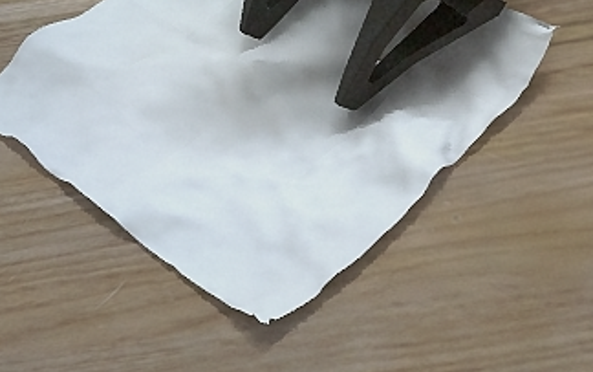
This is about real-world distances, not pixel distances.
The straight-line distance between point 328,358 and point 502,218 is 9.1 cm.
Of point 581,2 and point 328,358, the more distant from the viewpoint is point 581,2.
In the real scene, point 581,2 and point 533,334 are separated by 17.9 cm, point to point.
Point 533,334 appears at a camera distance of 49.3 cm.
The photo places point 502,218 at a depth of 52.8 cm.
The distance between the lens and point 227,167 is 55.4 cm.
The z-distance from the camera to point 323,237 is 52.2 cm.
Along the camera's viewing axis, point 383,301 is 51.0 cm out.
